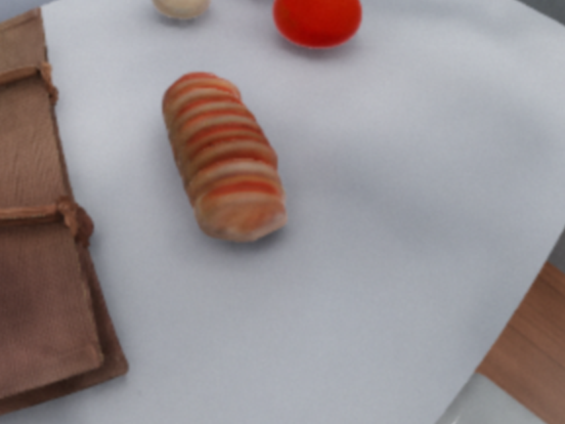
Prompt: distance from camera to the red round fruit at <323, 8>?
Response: 16.6 in

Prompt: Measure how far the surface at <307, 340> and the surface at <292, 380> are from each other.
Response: 1.0 in

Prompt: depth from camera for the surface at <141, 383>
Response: 9.6 in

